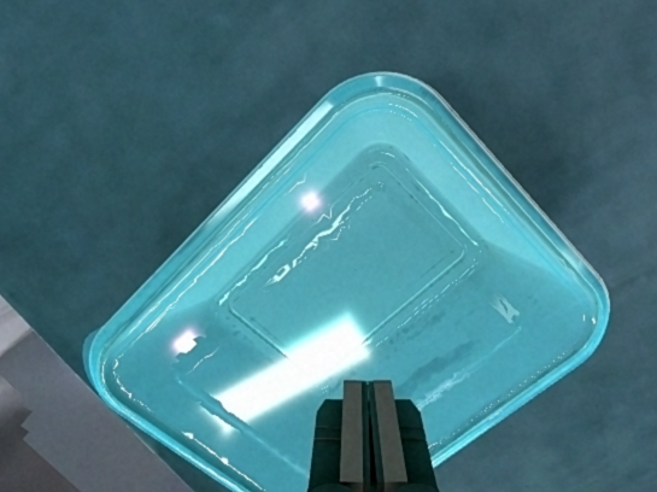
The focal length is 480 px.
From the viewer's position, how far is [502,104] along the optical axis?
176 mm

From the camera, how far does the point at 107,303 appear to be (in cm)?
21.2

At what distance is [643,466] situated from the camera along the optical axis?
0.24 metres

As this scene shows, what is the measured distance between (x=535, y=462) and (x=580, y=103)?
0.576 ft

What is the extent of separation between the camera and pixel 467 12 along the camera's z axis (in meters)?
0.17

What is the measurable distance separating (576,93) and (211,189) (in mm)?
142

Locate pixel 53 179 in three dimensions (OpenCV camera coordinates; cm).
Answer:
(-10.6, -2.6, 19.2)

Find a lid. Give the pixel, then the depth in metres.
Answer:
(488, 302), 0.146 metres

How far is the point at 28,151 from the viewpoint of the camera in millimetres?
188

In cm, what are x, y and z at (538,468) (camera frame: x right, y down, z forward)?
(10.6, 11.2, 24.4)

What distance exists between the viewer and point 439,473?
246mm

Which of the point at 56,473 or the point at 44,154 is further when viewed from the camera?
the point at 56,473

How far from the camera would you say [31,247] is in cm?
20.3

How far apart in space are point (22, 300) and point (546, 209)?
223mm

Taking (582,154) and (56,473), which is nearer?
(582,154)

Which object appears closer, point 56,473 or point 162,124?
point 162,124

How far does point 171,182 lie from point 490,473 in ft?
0.68

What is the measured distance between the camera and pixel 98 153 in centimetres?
18.7
